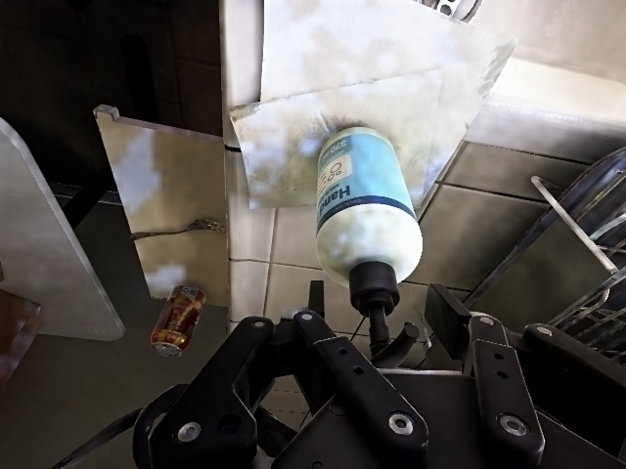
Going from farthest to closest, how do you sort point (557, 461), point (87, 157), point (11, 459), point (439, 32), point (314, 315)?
point (87, 157) → point (11, 459) → point (439, 32) → point (314, 315) → point (557, 461)

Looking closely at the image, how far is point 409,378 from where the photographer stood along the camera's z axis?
91 millimetres

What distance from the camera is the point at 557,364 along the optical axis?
4.51 inches

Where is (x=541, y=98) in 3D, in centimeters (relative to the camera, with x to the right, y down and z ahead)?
(19.3, -11.6, 25.5)

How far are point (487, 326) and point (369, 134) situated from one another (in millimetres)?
167

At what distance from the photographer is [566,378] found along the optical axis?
108mm

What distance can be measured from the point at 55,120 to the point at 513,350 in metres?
1.653

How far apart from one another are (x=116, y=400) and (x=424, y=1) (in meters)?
1.156

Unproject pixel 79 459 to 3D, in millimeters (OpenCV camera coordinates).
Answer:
(-79, 77, 102)

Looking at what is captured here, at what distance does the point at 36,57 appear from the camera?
41.59 inches

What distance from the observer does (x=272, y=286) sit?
41.3 cm

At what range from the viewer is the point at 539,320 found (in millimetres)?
242

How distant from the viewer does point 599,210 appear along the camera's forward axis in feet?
0.892

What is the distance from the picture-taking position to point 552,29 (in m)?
0.362

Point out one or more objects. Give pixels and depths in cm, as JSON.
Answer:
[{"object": "metal utensil", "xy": [201, 224], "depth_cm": 47.2}, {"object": "dish rack", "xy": [520, 298], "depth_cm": 26.5}, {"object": "red soda can", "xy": [190, 308], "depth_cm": 55.5}]

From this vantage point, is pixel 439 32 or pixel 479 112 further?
pixel 479 112

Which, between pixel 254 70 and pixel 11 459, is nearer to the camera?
pixel 254 70

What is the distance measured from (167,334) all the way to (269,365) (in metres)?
0.469
